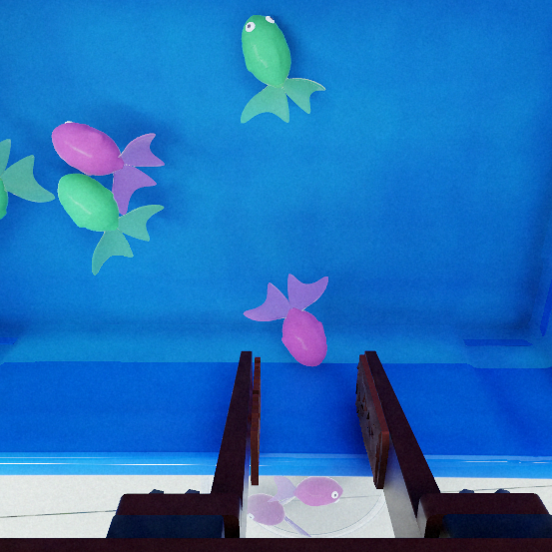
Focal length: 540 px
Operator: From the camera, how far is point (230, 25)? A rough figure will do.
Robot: 21 centimetres
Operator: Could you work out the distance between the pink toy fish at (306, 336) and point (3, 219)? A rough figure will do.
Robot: 14 centimetres
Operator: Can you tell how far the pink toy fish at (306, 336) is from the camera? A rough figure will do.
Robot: 22 centimetres
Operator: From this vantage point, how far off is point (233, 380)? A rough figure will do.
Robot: 22 centimetres
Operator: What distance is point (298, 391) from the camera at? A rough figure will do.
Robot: 21 centimetres
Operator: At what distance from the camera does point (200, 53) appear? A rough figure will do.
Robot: 21 centimetres
